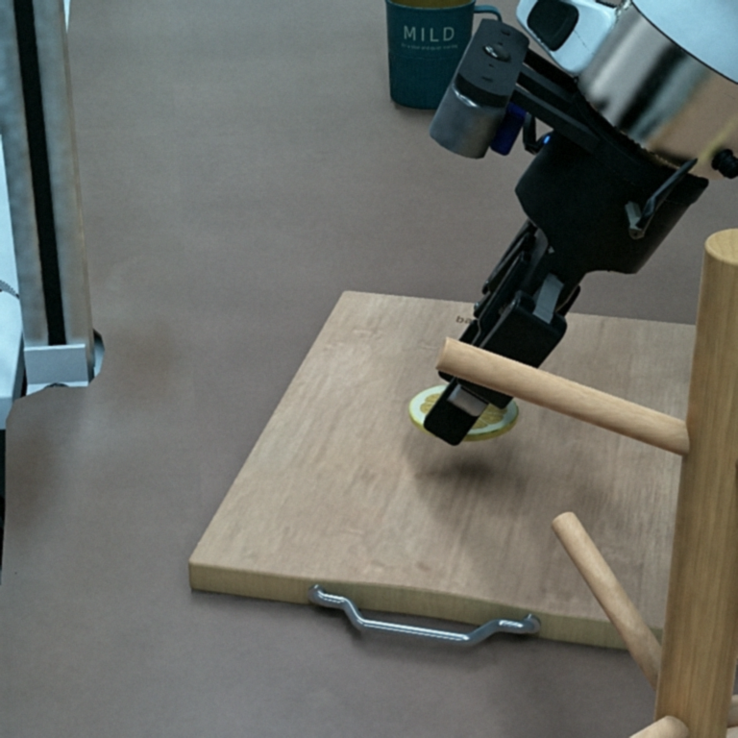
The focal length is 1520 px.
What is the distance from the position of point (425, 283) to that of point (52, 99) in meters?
0.324

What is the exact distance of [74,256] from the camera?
90.6cm

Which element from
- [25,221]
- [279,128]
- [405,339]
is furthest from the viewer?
[279,128]

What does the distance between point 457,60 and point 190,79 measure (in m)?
0.279

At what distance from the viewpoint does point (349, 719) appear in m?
0.670

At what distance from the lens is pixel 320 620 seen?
733mm

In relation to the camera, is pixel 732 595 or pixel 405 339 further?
pixel 405 339

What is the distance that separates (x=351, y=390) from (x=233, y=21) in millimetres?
912

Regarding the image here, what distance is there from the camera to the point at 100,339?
100.6 cm

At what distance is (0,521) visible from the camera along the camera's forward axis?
7.037 ft

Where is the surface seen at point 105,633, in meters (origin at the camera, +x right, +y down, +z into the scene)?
(-0.125, 0.126, 0.723)

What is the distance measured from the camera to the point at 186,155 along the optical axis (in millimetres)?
1316

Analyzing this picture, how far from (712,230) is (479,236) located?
18.1 cm

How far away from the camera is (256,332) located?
3.313 ft

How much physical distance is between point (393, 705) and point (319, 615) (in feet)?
0.245

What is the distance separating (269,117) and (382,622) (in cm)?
78.6

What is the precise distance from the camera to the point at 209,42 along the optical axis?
163.1cm

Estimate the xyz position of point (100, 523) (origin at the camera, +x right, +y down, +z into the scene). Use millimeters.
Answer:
(-142, 82, 807)

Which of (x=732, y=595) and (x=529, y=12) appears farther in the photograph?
(x=529, y=12)

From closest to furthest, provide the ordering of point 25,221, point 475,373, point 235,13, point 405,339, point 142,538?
point 475,373 → point 142,538 → point 25,221 → point 405,339 → point 235,13

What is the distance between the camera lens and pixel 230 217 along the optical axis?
1.190 metres

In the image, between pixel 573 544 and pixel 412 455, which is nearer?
pixel 573 544

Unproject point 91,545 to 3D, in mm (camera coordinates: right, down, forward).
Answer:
(-144, 91, 789)
